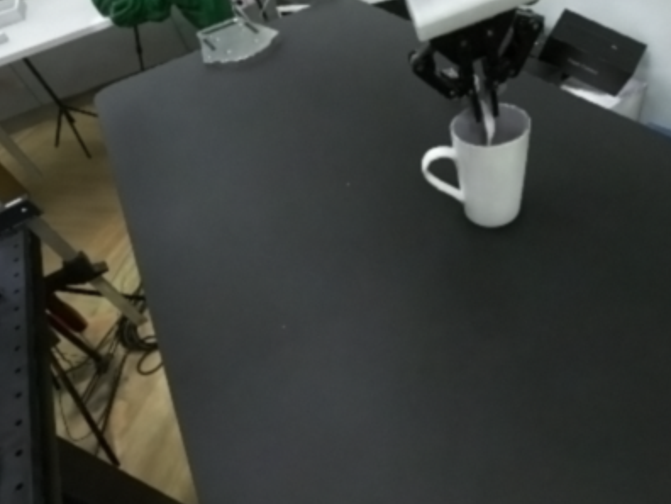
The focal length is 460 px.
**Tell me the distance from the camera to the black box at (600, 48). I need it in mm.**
around 923 mm

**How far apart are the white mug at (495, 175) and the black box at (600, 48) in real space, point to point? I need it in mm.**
around 713 mm

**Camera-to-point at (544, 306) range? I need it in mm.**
around 454 mm

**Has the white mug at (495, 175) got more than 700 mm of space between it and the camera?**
nope

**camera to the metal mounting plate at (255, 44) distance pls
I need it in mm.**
around 1064 mm

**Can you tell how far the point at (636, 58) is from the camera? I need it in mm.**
around 909 mm

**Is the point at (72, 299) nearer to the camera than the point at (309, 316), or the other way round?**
the point at (309, 316)

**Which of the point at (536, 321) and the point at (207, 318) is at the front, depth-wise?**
the point at (536, 321)

